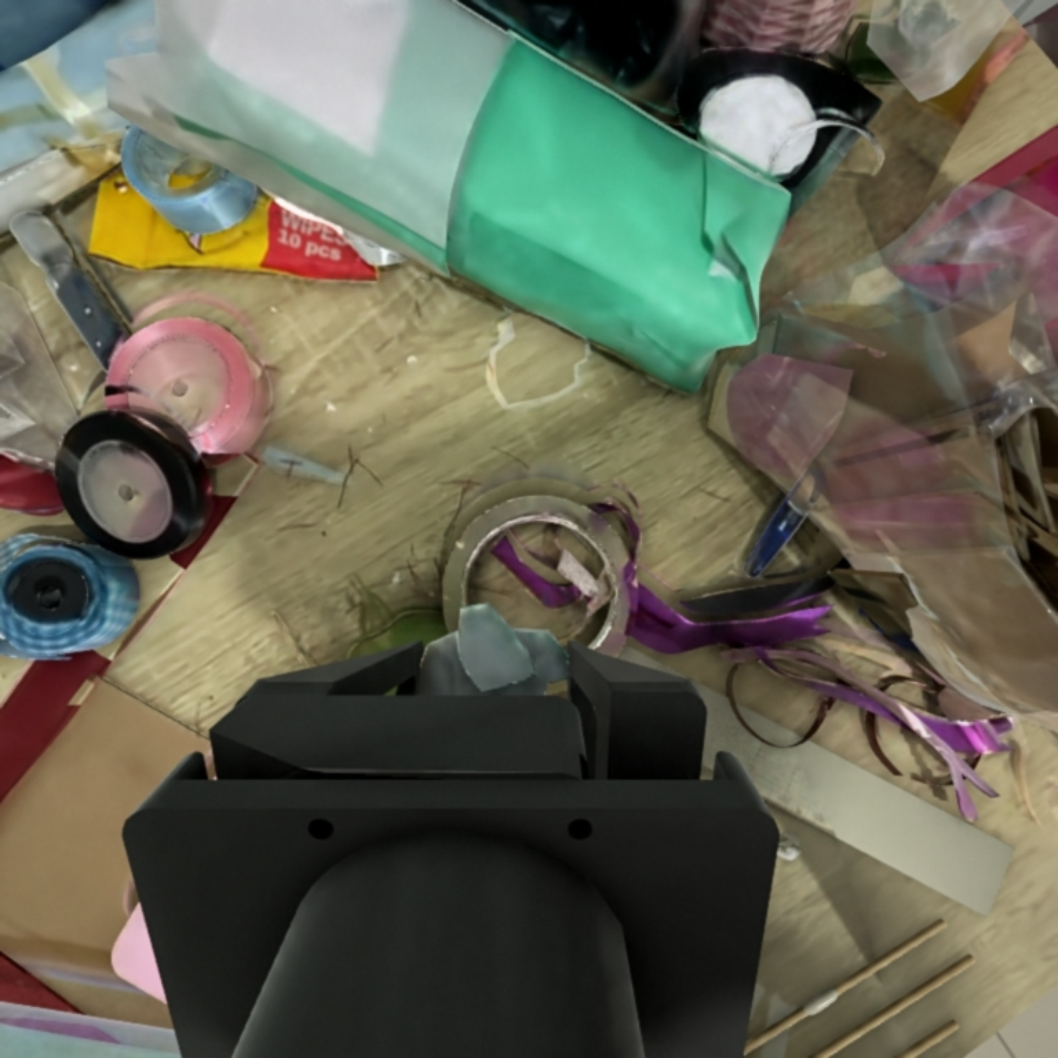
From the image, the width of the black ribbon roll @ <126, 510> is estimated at 7.2 cm.
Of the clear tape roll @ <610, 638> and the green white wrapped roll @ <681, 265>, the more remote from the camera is the clear tape roll.
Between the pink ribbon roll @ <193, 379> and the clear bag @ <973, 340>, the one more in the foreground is the clear bag.
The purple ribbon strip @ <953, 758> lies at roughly 23.7 cm from the camera.
